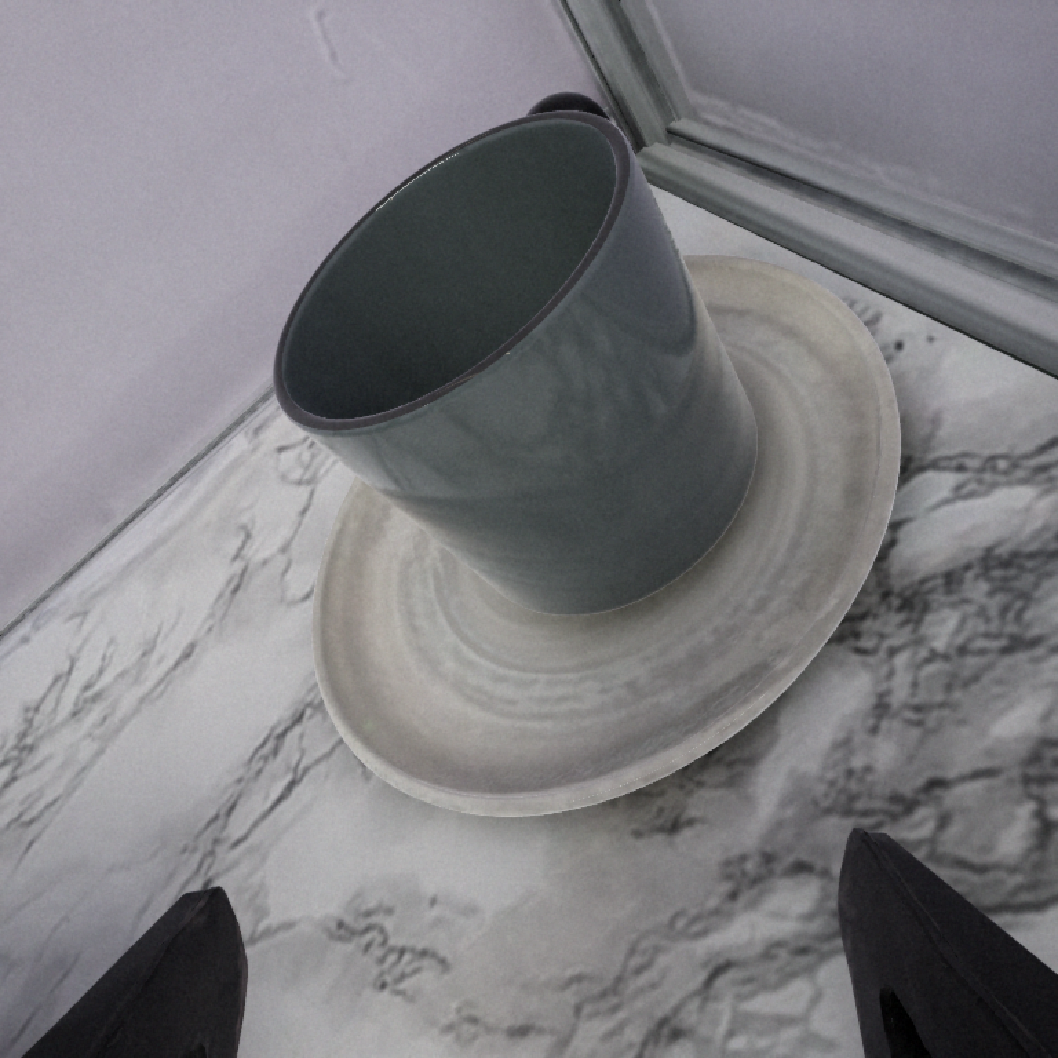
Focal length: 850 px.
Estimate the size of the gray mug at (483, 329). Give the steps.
True size ≈ 12.5 cm
Edge pixels: (403, 181), (633, 603)
Apparent size = √((633 − 403)² + (603 − 181)²) = 481 px
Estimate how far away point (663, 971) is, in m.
0.177
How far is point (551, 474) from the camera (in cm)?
17.7
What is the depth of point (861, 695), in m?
0.186
